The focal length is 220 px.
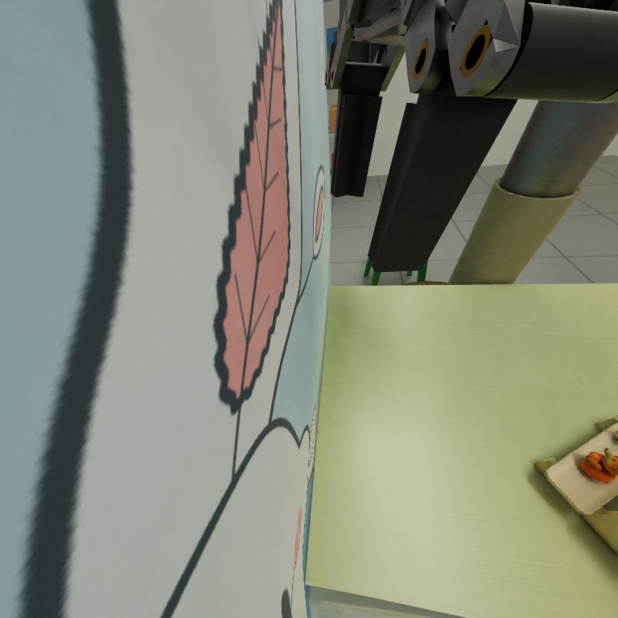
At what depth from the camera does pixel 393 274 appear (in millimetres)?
1759

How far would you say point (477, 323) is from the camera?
21.37 inches

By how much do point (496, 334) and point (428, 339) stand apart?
0.15 metres

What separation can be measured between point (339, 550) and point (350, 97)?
1.667 ft

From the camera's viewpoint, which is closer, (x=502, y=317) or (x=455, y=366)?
(x=455, y=366)

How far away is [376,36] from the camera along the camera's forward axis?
0.09 metres

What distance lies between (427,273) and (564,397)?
1452 millimetres

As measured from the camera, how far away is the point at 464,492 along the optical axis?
1.135ft

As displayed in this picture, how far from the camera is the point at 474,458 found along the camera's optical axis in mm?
372

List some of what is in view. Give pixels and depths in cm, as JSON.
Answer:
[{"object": "orange animal figurine", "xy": [597, 464], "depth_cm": 29.3}]

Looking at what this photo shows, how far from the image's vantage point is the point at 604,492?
0.30 metres

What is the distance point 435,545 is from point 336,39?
544 millimetres

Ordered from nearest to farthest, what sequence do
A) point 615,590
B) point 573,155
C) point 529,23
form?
point 529,23, point 615,590, point 573,155

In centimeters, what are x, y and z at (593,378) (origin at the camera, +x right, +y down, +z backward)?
(55.4, 13.5, -43.1)

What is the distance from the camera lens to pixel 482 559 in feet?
0.98

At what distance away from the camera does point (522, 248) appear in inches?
21.16

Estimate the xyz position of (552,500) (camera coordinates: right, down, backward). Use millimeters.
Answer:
(361, 285, -328)

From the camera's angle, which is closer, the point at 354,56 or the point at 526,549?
the point at 526,549
